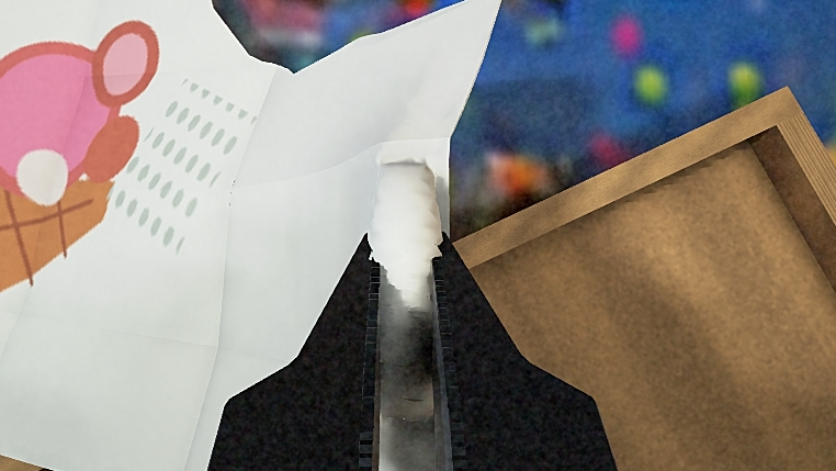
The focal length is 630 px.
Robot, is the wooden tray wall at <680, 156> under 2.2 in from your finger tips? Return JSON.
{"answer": false}
